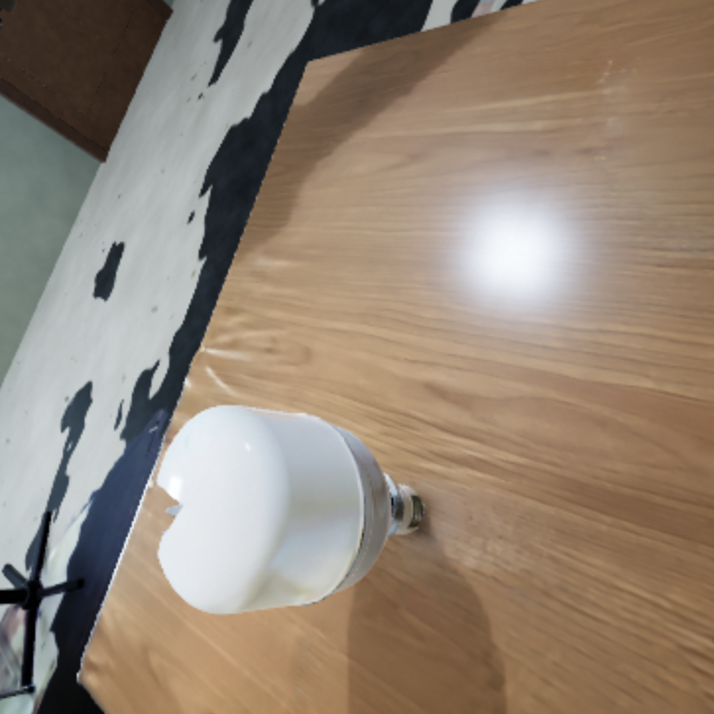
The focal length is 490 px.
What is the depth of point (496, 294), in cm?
34.7
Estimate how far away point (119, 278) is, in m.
2.27
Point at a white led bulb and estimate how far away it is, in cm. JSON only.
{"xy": [284, 496], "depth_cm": 19.7}
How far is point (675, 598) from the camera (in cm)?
24.5
